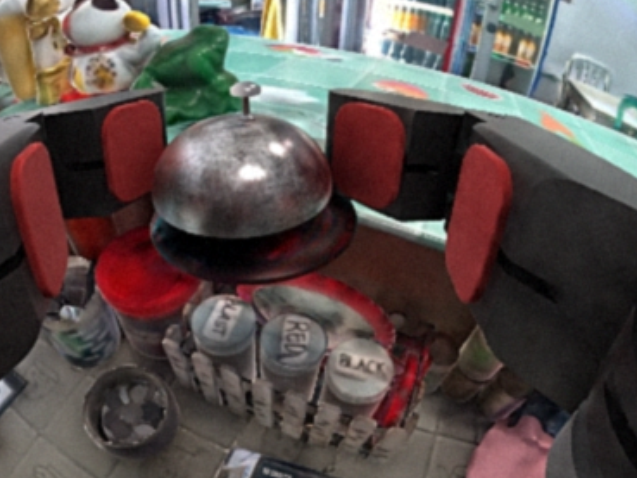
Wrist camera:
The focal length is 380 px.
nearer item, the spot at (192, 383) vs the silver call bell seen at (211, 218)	the silver call bell seen at (211, 218)
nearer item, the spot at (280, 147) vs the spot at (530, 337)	the spot at (530, 337)
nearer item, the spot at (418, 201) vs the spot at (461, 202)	the spot at (461, 202)
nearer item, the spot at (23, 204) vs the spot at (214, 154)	the spot at (23, 204)
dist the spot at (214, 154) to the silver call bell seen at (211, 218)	1.9 centimeters
